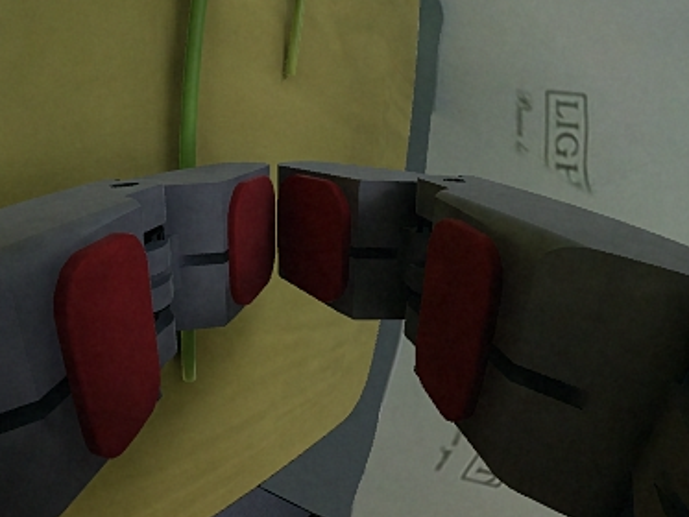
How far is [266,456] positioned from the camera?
0.22 m

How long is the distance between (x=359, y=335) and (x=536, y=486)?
0.820ft

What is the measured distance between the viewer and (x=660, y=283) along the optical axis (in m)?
0.04

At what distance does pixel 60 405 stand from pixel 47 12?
3.51 inches

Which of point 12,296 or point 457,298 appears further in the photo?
point 457,298

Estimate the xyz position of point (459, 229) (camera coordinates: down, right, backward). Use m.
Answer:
(-0.004, 0.017, -0.065)

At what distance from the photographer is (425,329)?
0.08m

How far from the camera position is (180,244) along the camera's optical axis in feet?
0.30

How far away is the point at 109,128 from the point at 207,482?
15.2 cm

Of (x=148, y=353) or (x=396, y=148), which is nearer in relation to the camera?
(x=148, y=353)

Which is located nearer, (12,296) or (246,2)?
(12,296)

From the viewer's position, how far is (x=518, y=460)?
5.7cm

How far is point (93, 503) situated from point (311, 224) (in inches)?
4.48

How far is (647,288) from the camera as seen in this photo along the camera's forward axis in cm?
4.3

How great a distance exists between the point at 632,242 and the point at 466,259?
2.4 centimetres

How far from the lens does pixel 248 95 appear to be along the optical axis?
0.15 metres

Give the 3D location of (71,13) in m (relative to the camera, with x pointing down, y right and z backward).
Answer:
(-0.060, -0.062, -0.081)

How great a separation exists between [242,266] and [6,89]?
0.07 metres

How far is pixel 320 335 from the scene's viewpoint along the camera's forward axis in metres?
0.24

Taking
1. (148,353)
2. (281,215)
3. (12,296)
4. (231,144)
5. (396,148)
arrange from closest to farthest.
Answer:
(12,296), (148,353), (281,215), (231,144), (396,148)

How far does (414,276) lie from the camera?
99 mm

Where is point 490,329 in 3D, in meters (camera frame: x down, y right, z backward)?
(0.010, 0.021, -0.060)

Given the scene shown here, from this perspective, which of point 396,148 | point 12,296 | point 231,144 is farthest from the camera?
point 396,148
